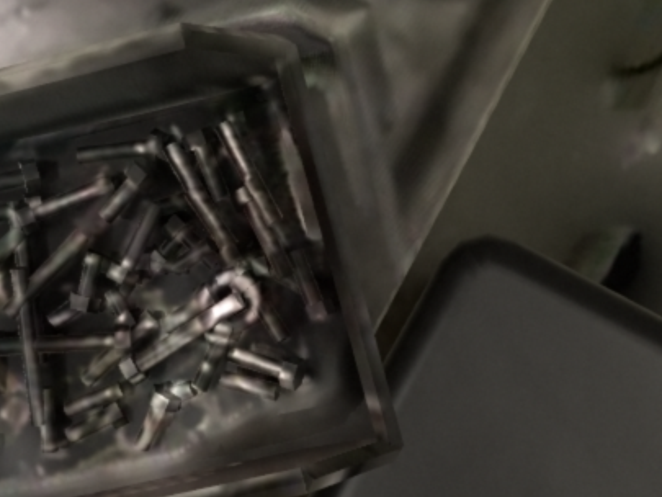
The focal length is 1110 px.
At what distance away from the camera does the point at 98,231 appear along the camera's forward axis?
0.266 meters

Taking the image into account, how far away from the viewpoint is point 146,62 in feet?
0.774

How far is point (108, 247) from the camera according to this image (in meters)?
0.267

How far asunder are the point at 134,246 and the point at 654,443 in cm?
72.8

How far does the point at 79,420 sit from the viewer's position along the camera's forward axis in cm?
26.7

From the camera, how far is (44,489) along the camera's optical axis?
10.55 inches

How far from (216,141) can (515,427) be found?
0.691 meters

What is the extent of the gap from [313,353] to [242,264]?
27 mm

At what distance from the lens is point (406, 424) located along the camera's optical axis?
0.916m

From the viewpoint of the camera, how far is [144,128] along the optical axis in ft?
0.872

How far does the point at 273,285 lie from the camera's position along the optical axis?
262 mm

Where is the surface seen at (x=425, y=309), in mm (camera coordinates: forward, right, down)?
(935, 78, 52)

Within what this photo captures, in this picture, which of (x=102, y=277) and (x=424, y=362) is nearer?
(x=102, y=277)

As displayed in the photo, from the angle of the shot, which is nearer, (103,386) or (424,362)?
(103,386)

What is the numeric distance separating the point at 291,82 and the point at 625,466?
0.725 metres

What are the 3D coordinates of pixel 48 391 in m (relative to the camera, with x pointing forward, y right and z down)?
(0.262, -0.068, 0.034)
